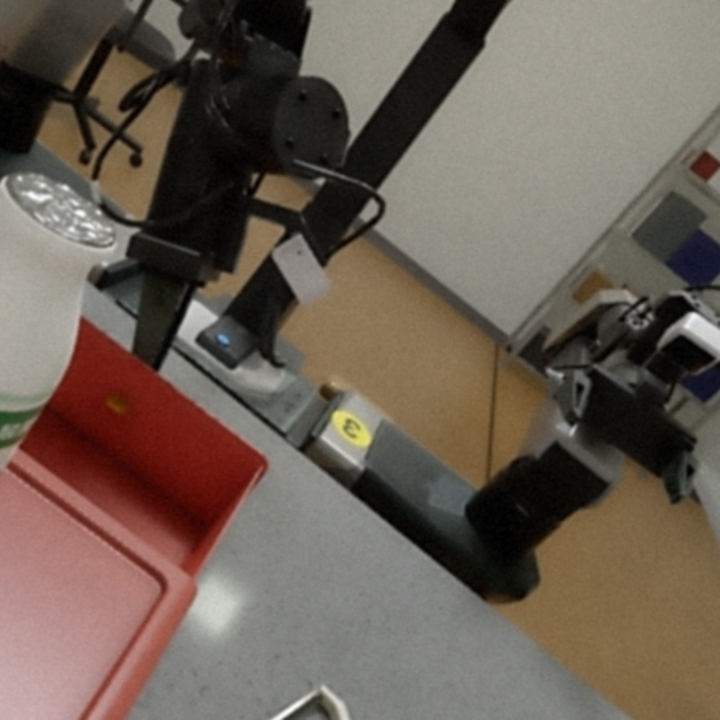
Guess how far the point at (x=170, y=666) is from the lens. [cm] 41.4 cm, roughly.
Check whether the point at (x=218, y=332) lies at a greater depth than the point at (x=233, y=421). yes
the point at (x=331, y=435) vs the point at (x=86, y=671), which is further away That would be the point at (x=331, y=435).
How far off is the point at (x=159, y=446) from whoever took this picture? [cm] Roughly 49.6 cm.
What's the depth of the point at (x=164, y=585) in this frame? [cm] Somewhere near 34.4 cm.
Report the point-to-point distance between the point at (x=331, y=435) and the point at (x=164, y=585). [cm] They're about 44.2 cm apart.
